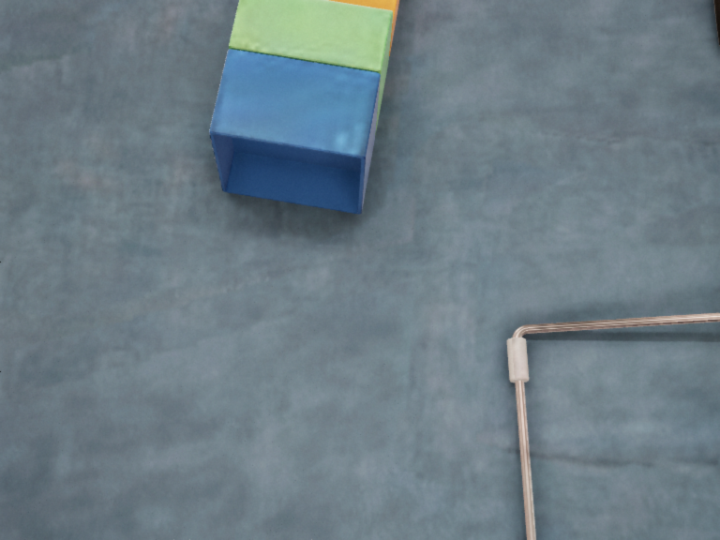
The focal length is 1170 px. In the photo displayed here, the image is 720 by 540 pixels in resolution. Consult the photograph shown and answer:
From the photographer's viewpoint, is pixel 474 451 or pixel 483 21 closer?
pixel 474 451

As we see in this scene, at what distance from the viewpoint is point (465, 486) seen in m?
0.479

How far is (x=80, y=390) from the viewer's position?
0.487 meters

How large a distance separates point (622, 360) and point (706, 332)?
3.9cm

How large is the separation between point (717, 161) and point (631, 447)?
0.139m

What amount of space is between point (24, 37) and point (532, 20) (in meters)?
0.236

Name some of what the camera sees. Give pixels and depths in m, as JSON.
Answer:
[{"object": "wire stand", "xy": [518, 367], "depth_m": 0.487}]

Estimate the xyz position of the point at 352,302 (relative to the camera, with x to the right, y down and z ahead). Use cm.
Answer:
(-0.3, 1.4, 50.2)

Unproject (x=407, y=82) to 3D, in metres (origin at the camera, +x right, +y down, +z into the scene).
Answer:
(0.022, -0.086, 0.536)

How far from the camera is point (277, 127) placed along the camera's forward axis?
458 millimetres

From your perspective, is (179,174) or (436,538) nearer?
(436,538)

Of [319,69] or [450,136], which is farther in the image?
[450,136]

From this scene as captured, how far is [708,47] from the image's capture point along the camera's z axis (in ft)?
1.789

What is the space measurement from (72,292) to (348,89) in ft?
0.486

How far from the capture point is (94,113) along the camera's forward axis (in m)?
0.527

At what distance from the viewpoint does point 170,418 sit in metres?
0.484

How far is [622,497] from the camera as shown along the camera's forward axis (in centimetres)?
47.9

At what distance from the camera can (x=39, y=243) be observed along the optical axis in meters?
0.507
